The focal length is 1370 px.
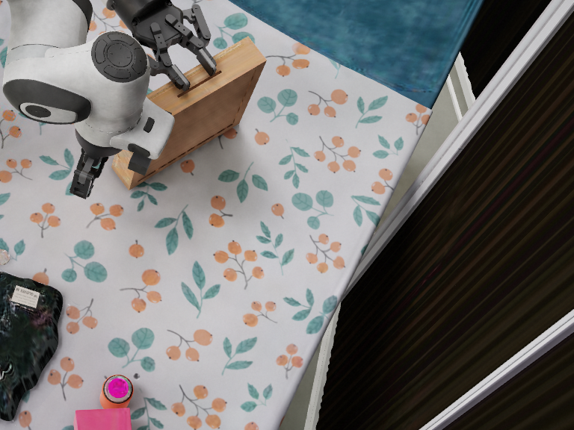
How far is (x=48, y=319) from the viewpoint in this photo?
202.5 centimetres

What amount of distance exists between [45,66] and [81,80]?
4.7 centimetres

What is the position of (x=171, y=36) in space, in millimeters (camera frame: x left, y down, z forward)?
(168, -259, 1995)

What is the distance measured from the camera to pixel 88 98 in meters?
1.696

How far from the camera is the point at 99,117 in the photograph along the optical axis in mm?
1742

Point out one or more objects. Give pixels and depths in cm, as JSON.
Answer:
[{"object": "orange cylinder", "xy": [118, 387], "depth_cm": 196.7}]

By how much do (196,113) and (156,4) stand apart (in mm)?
172

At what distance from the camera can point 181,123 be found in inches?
80.32

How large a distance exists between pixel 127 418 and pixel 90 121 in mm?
448

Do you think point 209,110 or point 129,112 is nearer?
point 129,112

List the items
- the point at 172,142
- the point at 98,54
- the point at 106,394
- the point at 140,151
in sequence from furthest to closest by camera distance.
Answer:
the point at 172,142 > the point at 106,394 > the point at 140,151 > the point at 98,54

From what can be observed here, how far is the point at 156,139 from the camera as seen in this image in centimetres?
180.7

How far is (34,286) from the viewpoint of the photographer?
2.041m

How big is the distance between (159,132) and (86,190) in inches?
5.85

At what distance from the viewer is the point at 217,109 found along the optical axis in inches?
82.54

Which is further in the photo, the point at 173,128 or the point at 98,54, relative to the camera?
the point at 173,128

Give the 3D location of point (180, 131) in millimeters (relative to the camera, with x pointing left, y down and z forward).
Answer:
(160, -126, 2071)

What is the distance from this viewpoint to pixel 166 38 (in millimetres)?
1992
